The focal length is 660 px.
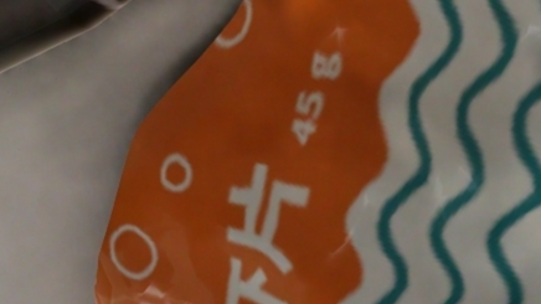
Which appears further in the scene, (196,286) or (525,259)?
(196,286)

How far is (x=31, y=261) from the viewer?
14.1 centimetres

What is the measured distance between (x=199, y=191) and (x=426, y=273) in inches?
1.49

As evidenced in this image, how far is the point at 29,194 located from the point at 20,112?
19mm

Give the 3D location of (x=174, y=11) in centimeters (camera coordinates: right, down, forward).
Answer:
(-1.7, -2.4, 11.3)

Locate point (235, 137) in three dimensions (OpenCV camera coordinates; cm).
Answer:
(-0.6, -0.2, 10.7)

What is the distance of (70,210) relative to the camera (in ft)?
0.44

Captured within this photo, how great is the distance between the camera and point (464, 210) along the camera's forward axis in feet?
0.30

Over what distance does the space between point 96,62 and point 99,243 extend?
4.2 centimetres

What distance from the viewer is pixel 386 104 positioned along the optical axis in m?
0.10

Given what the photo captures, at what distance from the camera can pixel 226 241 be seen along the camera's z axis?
0.357 ft

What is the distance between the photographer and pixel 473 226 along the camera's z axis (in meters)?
0.09

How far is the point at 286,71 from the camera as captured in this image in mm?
103

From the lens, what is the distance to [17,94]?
0.12 metres

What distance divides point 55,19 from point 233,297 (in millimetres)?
55

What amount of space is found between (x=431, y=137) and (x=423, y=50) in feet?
0.04

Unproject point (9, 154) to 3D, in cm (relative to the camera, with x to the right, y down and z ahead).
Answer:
(-5.1, 0.1, 12.6)

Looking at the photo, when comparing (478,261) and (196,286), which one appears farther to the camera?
(196,286)

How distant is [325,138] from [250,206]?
17 mm

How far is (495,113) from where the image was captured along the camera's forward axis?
89 mm
